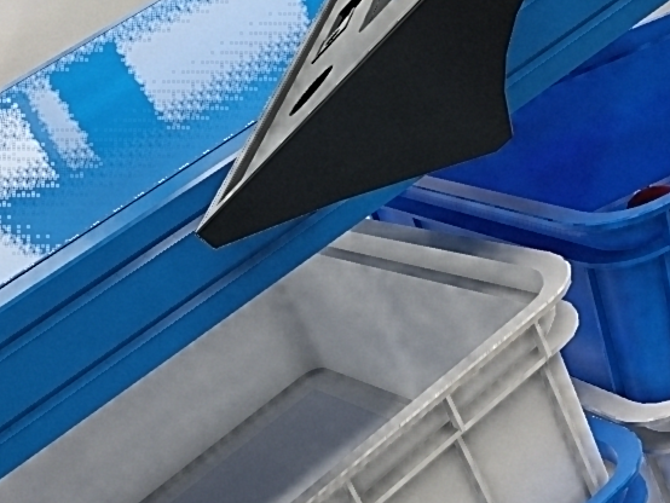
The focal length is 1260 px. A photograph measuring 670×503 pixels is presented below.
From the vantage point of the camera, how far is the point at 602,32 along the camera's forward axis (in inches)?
24.23

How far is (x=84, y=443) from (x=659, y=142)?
0.55m

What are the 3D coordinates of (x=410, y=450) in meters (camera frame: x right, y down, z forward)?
(0.036, 0.095, 0.602)

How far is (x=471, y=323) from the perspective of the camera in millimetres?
726

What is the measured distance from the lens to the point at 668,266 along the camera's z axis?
693 millimetres

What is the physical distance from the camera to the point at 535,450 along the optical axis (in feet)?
2.14

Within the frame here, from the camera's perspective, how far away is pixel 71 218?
0.54 meters

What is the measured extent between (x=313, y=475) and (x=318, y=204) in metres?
0.44

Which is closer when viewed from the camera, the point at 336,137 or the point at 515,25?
the point at 336,137

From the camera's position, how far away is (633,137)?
1.07m

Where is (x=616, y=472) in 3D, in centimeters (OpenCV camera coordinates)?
(15.2, 11.9, 67.7)

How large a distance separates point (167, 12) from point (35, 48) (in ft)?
1.73

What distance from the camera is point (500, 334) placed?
2.012 feet

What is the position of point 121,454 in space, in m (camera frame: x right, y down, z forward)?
(-0.149, 0.141, 0.880)

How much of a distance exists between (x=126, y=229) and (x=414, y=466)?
18.8 cm

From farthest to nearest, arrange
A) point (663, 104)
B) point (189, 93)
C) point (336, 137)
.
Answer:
1. point (663, 104)
2. point (189, 93)
3. point (336, 137)

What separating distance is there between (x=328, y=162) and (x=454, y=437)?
0.23 m

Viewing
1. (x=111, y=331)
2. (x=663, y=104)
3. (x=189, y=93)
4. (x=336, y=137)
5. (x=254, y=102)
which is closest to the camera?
(x=336, y=137)

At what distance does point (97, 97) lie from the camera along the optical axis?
0.72 metres

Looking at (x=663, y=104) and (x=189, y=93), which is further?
(x=663, y=104)

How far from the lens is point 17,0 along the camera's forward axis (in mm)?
1346

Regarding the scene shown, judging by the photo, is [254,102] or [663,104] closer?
[254,102]

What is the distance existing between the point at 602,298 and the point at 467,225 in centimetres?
11.1
